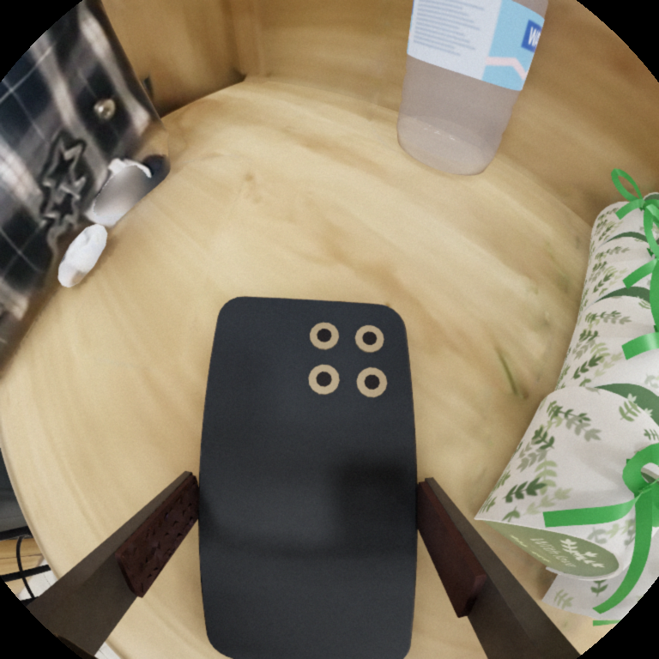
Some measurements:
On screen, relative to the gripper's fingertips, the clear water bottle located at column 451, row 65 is higher.
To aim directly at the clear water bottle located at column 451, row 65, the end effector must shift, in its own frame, up.
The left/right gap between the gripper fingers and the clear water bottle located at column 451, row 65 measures 8.4cm to the right.
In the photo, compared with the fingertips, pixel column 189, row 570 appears lower.
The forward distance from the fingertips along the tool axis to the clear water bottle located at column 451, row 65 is 1.1cm.
